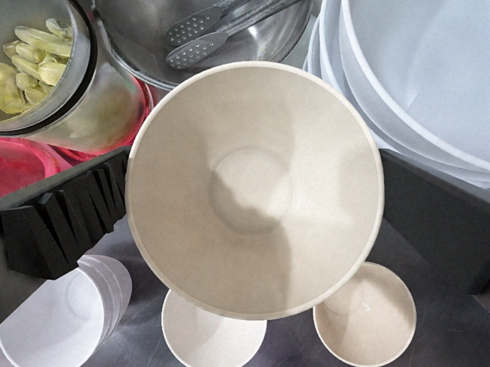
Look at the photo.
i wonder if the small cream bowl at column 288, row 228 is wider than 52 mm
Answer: yep
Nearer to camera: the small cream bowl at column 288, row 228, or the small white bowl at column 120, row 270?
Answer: small cream bowl
